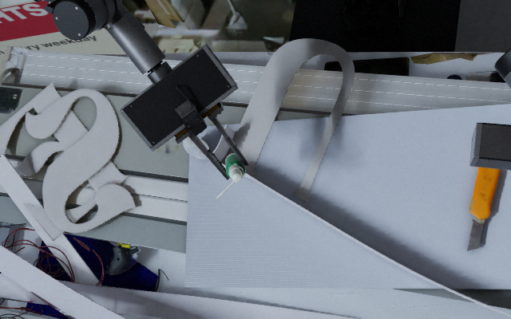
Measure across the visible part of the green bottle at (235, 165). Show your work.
True size ≈ 2.9 cm
Endpoints: (226, 173), (241, 161)
Apparent size = √((241 - 226)² + (173 - 161)²) = 19 px
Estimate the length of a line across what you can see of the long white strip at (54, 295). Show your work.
True size ≈ 5.1 cm
Endpoints: (49, 305), (62, 283)
Apparent size = √((62 - 49)² + (305 - 283)²) = 26 px
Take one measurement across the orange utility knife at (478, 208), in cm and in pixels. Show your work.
True size ≈ 3.3 cm
Endpoints: (469, 206), (490, 211)
Apparent size = √((490 - 469)² + (211 - 206)²) = 22 px
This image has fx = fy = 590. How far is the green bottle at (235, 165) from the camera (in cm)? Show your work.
Depth = focal length · true size / apparent size = 590 · 2.9 / 19 = 90.1 cm
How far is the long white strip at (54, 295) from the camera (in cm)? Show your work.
Depth = focal length · true size / apparent size = 590 · 5.1 / 26 = 115.7 cm
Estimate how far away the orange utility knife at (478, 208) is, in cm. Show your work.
Depth = focal length · true size / apparent size = 590 · 3.3 / 22 = 88.5 cm
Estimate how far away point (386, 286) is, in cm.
98.5
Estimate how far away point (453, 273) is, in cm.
96.2
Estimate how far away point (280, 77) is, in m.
1.119
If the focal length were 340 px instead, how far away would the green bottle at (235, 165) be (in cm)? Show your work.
Depth = focal length · true size / apparent size = 340 · 2.9 / 19 = 51.9 cm
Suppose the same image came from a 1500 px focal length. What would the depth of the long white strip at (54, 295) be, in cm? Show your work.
Depth = focal length · true size / apparent size = 1500 · 5.1 / 26 = 294.2 cm
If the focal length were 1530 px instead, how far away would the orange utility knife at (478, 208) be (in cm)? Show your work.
Depth = focal length · true size / apparent size = 1530 · 3.3 / 22 = 229.5 cm
